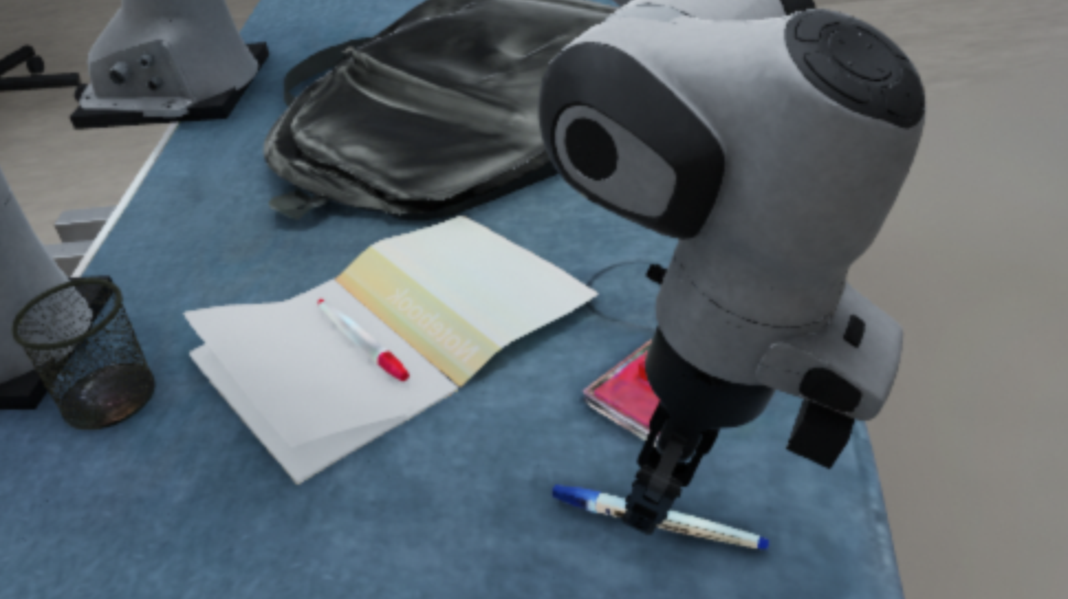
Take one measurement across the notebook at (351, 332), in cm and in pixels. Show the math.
True size ≈ 29.0 cm
Edges: (230, 404), (508, 241)
Size in the image = √((508 - 230)² + (404 - 241)²) = 322 px
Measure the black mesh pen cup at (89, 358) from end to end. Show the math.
True size ≈ 12.7 cm
Edges: (53, 286), (121, 422)
Size in the image = √((121 - 53)² + (422 - 286)²) = 152 px
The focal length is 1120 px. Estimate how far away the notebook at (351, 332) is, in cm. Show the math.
Depth = focal length · true size / size in the image = 1120 · 29.0 / 322 = 100.9 cm
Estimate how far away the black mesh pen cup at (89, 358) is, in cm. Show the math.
Depth = focal length · true size / size in the image = 1120 · 12.7 / 152 = 93.6 cm
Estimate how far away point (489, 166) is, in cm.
110.2
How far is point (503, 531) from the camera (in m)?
0.77
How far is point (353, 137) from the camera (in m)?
1.16
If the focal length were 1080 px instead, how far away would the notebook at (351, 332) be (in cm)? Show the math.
Depth = focal length · true size / size in the image = 1080 · 29.0 / 322 = 97.3 cm
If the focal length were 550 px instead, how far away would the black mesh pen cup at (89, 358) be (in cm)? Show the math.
Depth = focal length · true size / size in the image = 550 · 12.7 / 152 = 46.0 cm
